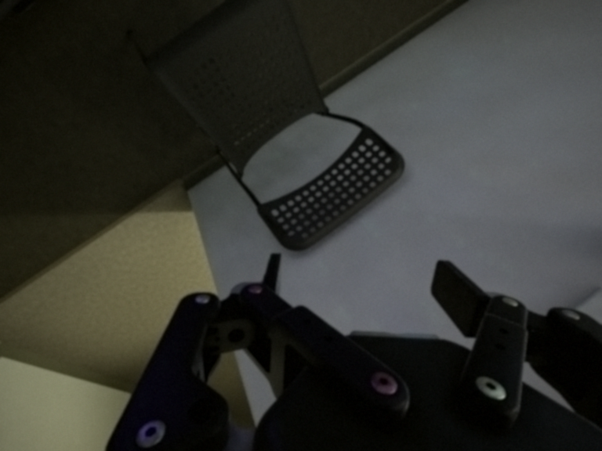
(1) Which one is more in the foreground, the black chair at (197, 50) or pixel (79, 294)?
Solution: The black chair at (197, 50) is closer to the camera.
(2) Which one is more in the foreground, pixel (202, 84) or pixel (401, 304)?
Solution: Pixel (401, 304) is closer to the camera.
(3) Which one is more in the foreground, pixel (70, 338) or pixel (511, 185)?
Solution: Pixel (511, 185) is closer to the camera.
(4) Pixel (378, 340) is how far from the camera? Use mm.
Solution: It's about 88 mm away.
